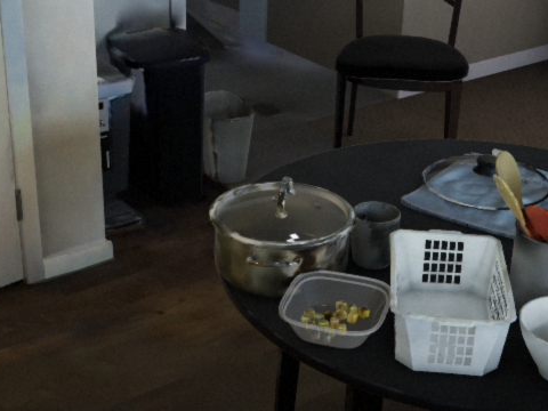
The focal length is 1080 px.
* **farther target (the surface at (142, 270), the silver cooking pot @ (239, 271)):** the surface at (142, 270)
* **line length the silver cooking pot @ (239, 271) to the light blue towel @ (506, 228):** 0.6 meters
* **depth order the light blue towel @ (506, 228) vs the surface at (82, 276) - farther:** the surface at (82, 276)
